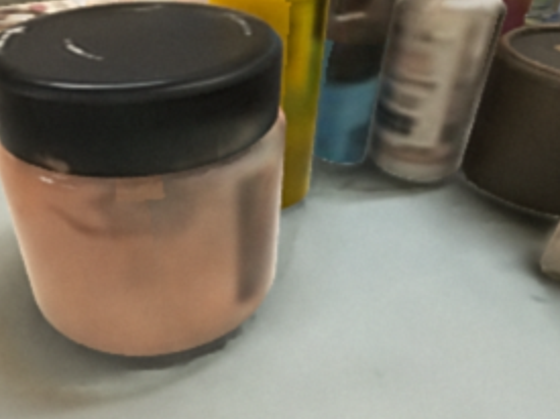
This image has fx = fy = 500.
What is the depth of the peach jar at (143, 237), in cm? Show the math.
Physical size ≈ 6.1 cm
Endpoints: (20, 249), (278, 225)
Size in pixels = √((278 − 20)² + (249 − 225)²) = 259 px
Depth = focal length × physical size / size in pixels = 500 × 6.1 / 259 = 11.8 cm
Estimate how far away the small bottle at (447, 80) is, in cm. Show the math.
Physical size ≈ 3.4 cm
Endpoints: (385, 62), (482, 91)
Size in pixels = √((482 − 385)² + (91 − 62)²) = 101 px
Depth = focal length × physical size / size in pixels = 500 × 3.4 / 101 = 16.8 cm
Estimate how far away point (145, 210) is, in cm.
9.6
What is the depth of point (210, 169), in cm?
9.9
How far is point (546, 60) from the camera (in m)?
0.170
